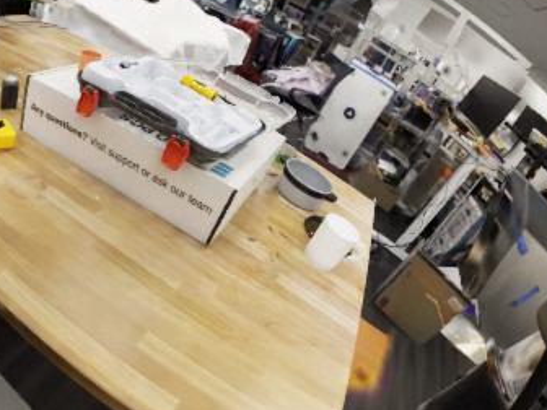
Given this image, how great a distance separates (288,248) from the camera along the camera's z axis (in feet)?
2.215

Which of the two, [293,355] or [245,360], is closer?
[245,360]

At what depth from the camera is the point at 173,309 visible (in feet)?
1.431

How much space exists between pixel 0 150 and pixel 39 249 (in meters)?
0.246

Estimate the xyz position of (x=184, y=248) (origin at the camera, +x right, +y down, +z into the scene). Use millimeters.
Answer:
(-133, 64, 537)

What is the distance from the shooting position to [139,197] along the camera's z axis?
0.562 m

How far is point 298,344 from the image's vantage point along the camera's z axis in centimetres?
49.6

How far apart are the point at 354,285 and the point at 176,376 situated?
418 millimetres

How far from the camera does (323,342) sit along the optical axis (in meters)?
0.523

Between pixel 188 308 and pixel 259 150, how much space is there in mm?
332

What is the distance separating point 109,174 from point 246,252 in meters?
0.260

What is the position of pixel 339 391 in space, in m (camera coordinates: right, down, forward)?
(0.098, 0.254, 0.461)

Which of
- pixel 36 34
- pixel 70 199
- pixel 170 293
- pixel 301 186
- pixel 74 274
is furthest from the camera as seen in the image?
pixel 36 34

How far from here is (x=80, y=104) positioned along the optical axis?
19.40 inches

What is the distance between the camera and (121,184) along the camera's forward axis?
560mm

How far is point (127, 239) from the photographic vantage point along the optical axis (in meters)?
0.492

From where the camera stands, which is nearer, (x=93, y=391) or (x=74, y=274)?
(x=93, y=391)
